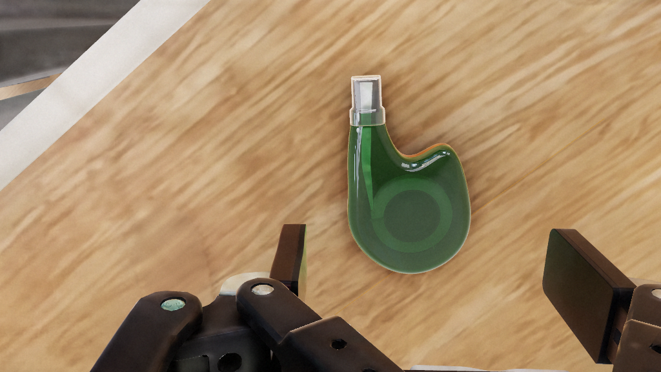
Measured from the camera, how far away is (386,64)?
211 mm

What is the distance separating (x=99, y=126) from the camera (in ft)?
0.724

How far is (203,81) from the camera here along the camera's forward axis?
0.214 m

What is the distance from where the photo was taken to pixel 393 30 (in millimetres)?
207

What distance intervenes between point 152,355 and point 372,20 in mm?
154

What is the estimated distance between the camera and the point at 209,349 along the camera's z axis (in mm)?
110

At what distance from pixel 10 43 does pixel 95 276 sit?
377mm

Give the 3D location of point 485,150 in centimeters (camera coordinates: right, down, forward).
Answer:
(6.5, -1.5, 22.2)

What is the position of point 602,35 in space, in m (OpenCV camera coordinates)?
(0.107, -0.059, 0.207)

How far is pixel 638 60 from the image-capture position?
209mm

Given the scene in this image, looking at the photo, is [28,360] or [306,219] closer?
[306,219]

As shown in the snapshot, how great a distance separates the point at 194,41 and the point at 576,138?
0.161 meters

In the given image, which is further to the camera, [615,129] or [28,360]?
[28,360]

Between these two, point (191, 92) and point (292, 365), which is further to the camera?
point (191, 92)

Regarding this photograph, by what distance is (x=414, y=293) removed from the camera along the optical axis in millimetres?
245

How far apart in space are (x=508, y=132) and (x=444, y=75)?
0.119 ft

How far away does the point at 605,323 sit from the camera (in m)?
0.127
